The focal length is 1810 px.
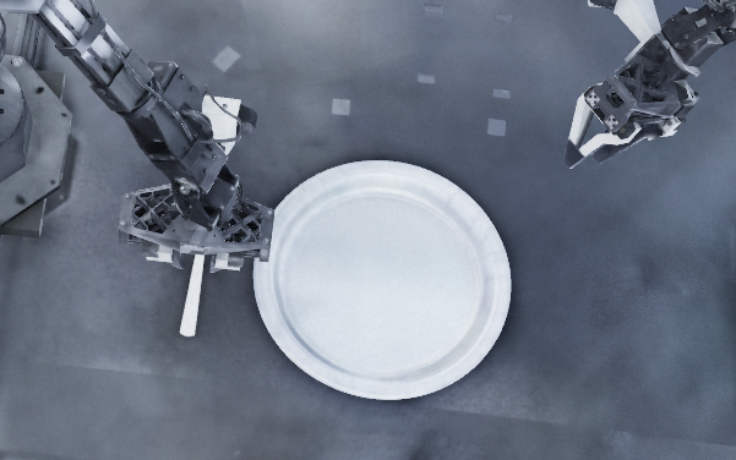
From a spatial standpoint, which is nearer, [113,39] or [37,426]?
[113,39]

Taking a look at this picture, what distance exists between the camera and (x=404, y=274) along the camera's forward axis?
1881 mm

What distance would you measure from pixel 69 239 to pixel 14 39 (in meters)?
0.243

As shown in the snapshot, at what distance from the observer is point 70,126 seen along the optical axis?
191.1 cm

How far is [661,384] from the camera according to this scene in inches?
73.28

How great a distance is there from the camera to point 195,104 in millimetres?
1625

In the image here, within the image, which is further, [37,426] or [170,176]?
[37,426]

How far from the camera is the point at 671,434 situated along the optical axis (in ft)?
6.036

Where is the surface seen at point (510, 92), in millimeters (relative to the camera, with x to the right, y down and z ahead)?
(155, -151, 1985)

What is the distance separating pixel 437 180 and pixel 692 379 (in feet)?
1.097

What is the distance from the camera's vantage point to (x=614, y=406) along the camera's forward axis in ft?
6.056

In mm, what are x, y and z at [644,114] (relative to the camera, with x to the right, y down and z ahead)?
(264, -111, 1735)

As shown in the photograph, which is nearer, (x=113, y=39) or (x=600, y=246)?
(x=113, y=39)

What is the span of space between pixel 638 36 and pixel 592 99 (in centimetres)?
8.6

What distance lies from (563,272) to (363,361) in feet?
0.780

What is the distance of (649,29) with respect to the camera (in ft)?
5.741

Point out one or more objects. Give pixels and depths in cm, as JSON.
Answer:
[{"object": "white plate", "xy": [349, 315], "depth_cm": 185.5}]

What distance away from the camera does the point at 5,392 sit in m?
1.783
